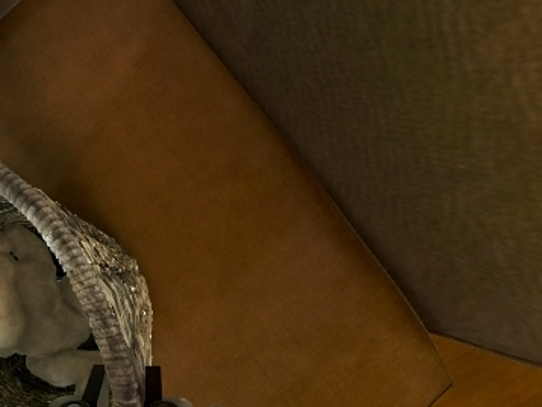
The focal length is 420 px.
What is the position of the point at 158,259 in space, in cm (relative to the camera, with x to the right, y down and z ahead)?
(-11.8, 5.8, 41.4)

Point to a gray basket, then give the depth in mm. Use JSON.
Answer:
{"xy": [103, 268], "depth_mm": 189}

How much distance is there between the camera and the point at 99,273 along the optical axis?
0.17m

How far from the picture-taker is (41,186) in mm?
401

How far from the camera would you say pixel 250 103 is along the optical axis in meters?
0.46

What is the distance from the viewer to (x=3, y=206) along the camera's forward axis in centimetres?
28.9

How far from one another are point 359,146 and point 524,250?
139 millimetres

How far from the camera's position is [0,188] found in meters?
0.13

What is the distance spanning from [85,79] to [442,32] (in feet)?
1.02

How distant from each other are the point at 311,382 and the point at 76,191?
0.31 m

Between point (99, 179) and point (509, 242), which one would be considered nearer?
point (509, 242)

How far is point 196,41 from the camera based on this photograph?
45.1 cm

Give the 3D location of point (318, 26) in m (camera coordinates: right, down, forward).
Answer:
(0.028, -0.133, 0.368)

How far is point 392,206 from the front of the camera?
41.5 cm

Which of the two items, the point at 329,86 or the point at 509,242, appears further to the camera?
the point at 329,86

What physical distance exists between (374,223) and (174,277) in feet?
0.65

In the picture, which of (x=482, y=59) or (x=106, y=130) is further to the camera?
(x=106, y=130)

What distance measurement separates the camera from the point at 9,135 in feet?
1.31
